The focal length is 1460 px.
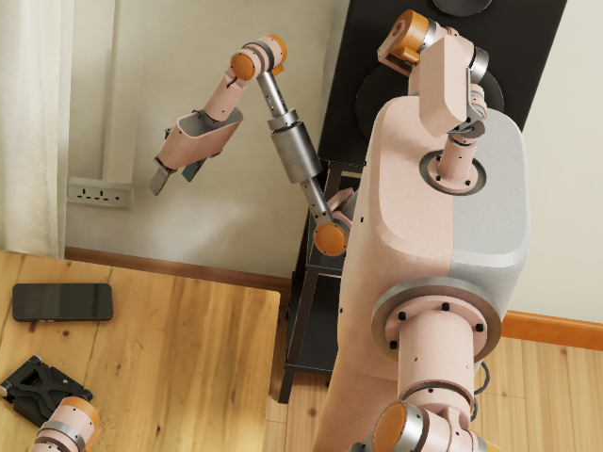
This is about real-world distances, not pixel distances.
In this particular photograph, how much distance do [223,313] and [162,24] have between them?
0.606m

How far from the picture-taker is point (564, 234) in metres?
3.093

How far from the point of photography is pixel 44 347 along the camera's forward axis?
2.388 meters

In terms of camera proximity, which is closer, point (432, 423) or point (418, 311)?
point (432, 423)

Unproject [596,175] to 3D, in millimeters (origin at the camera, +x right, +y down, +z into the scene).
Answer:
(600, -102, 2969)

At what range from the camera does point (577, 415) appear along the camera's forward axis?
3181mm

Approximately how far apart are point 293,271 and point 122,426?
0.933 m

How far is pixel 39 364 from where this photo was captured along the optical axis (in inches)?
91.93

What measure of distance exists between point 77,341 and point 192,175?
14.54 inches

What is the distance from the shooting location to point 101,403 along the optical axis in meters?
2.326

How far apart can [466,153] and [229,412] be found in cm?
69.0

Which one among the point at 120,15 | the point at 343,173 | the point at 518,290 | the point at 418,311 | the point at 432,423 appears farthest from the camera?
the point at 518,290

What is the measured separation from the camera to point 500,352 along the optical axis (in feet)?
10.748

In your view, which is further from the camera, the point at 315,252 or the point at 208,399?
the point at 315,252

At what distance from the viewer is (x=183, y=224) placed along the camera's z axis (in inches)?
123.45

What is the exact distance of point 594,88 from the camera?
9.219ft

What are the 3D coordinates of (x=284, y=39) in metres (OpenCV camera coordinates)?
(-0.033, -0.355, 2.768)
